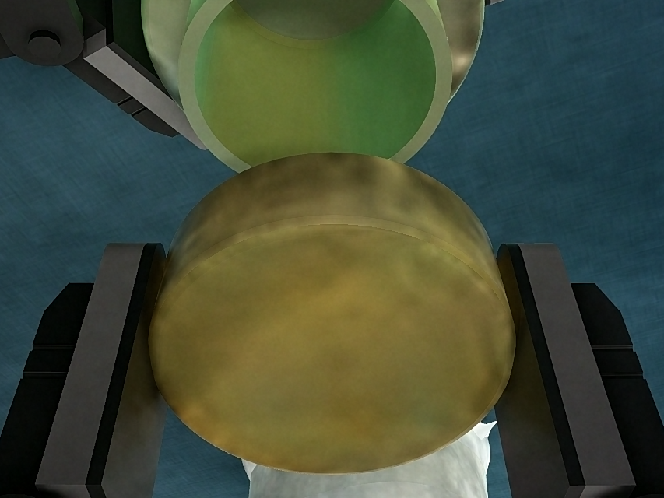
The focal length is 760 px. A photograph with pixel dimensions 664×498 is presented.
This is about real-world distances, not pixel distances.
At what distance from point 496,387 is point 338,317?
0.079 feet

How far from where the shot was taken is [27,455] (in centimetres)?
8.2

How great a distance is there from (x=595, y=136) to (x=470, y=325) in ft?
0.71

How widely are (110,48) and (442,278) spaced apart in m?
0.07

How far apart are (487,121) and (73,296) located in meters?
0.21

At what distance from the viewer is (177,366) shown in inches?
3.81

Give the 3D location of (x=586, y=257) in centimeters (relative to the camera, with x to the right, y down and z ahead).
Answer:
(11.0, 0.4, 33.3)

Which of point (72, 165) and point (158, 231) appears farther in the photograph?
point (158, 231)

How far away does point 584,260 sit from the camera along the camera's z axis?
0.33m

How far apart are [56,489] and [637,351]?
0.35 metres

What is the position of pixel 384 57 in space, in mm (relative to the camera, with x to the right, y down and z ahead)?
(10, -37, 148)

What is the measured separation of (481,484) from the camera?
0.38m

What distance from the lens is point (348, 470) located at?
0.364 feet

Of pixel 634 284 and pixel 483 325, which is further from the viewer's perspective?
pixel 634 284

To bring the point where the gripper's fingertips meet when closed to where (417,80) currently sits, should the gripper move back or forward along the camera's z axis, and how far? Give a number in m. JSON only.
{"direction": "forward", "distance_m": 0.024}

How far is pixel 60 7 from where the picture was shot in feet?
0.39

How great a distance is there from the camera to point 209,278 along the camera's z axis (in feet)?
0.29

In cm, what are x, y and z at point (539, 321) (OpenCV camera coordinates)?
(2.5, 0.9, 9.1)

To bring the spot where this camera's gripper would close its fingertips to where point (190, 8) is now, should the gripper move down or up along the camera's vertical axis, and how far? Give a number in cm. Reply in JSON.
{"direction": "up", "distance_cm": 4.5}

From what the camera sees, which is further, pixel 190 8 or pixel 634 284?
pixel 634 284

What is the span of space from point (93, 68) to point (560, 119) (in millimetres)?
194

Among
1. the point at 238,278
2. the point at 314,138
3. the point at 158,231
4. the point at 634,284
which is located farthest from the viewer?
the point at 634,284

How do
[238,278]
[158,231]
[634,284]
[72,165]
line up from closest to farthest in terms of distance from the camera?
1. [238,278]
2. [72,165]
3. [158,231]
4. [634,284]

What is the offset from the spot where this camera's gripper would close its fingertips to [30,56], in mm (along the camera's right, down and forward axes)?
(-50, -41, 19)

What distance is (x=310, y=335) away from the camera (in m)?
0.09

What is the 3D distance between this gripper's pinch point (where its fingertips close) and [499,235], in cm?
22.8

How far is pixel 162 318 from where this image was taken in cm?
9.2
